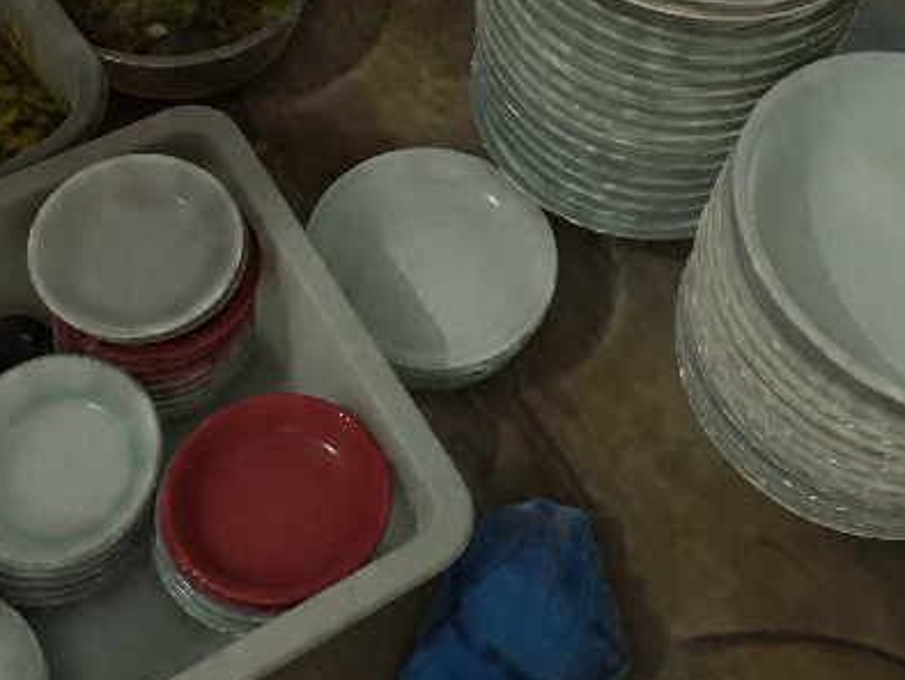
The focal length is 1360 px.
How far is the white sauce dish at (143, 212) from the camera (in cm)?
60.1
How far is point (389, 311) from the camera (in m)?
0.662
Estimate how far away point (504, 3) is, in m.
0.603
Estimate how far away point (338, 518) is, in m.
0.574
